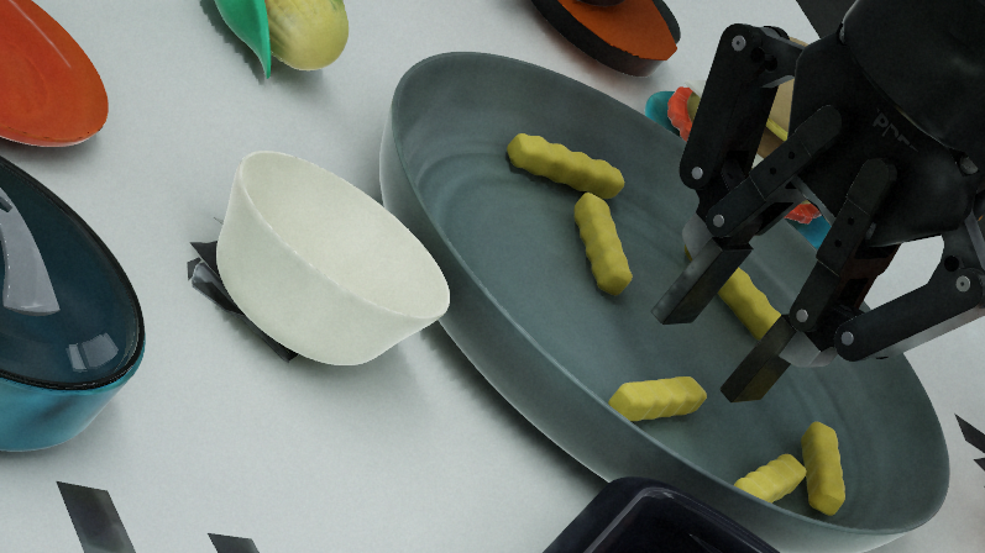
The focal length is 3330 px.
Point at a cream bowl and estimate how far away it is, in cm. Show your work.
Location: (370, 282)
Opposite edges: (230, 199), (411, 335)
Size in the image = √((411 - 230)² + (335 - 199)²) = 226 px
Physical size ≈ 7.1 cm
Distance from the camera = focal length · physical size / size in the image = 3330 · 7.1 / 226 = 104.6 cm
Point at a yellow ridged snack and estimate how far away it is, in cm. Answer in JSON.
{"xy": [634, 395], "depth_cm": 115.8}
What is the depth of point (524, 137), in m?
1.262
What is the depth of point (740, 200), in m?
1.147
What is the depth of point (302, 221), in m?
1.103
